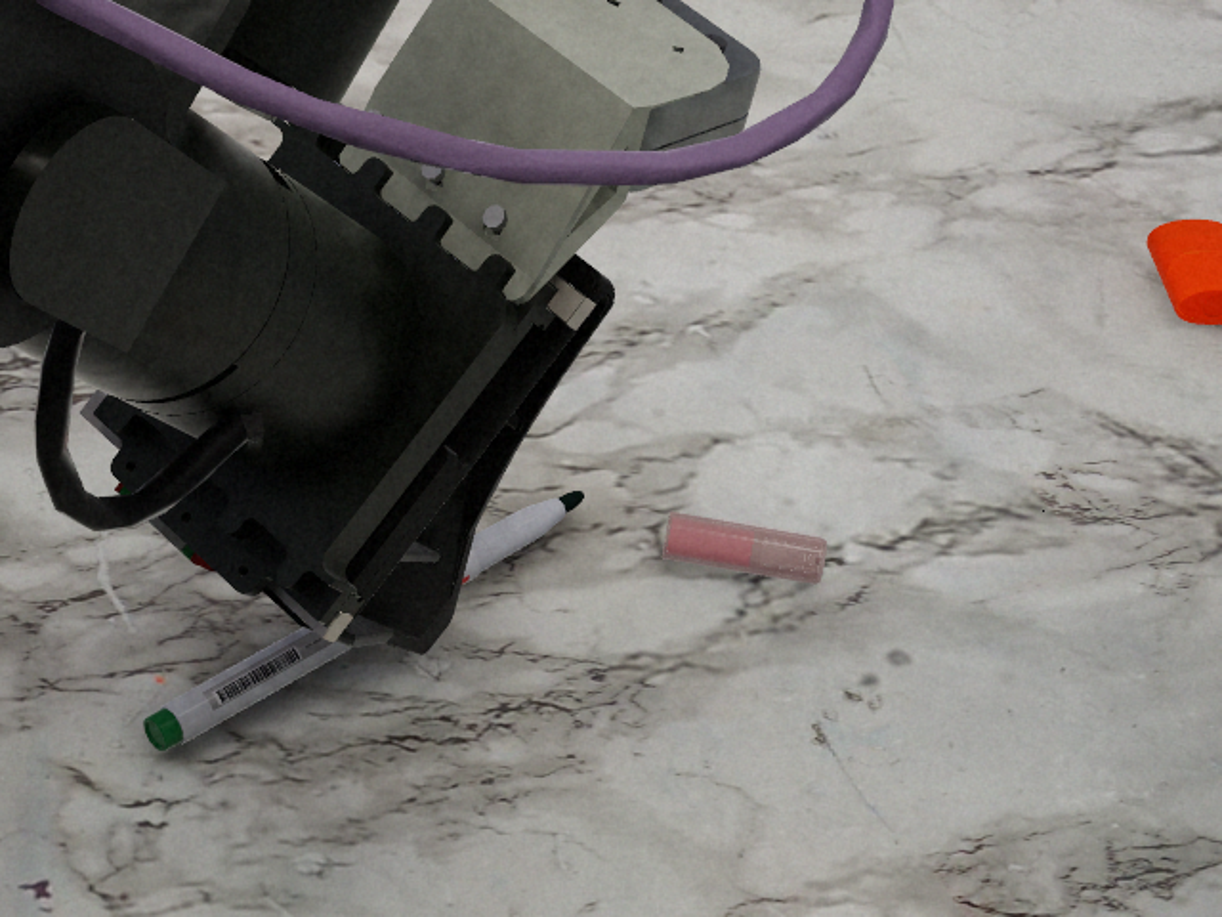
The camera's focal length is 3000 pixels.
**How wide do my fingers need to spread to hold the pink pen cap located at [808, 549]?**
1.3 cm

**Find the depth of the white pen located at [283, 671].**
72.2 cm

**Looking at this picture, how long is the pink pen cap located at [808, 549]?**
4.1 cm

